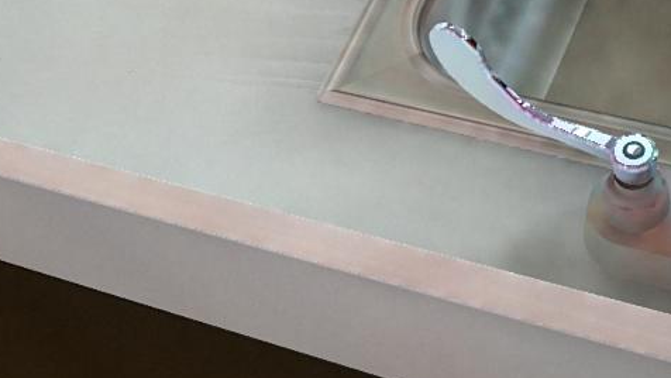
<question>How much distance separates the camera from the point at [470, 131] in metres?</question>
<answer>0.732 meters</answer>
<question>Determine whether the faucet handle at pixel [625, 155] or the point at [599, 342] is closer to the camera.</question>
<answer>The point at [599, 342]</answer>
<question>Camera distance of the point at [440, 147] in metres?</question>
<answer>0.733 meters</answer>
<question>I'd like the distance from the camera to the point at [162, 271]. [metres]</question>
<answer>0.670 meters</answer>
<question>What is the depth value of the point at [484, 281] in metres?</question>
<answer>0.564 meters</answer>
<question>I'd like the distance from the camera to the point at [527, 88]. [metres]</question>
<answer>0.879 meters</answer>
